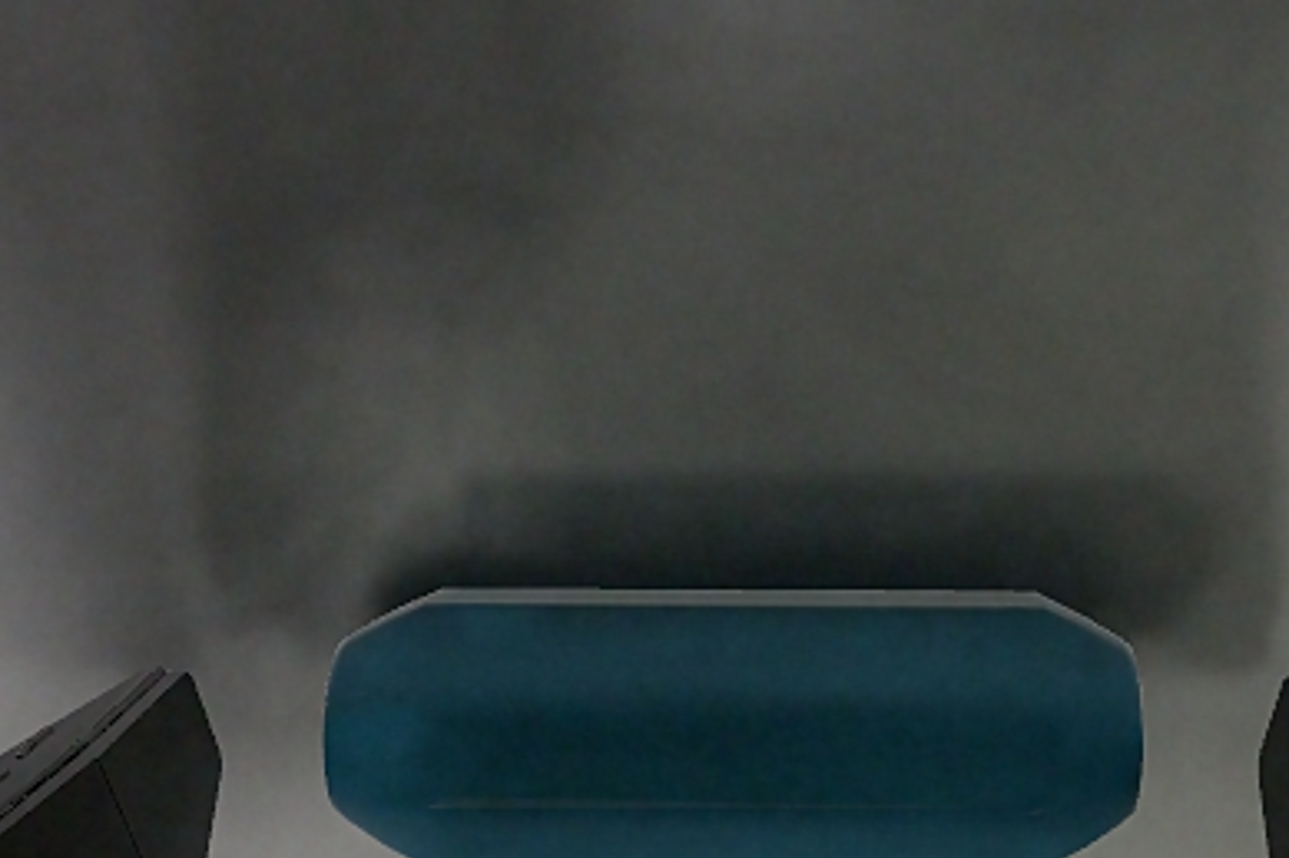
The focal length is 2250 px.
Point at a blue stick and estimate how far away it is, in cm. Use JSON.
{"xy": [889, 727], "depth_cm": 13.9}
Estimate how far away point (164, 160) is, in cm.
12.1
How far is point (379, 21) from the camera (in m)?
0.114
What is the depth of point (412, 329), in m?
0.131
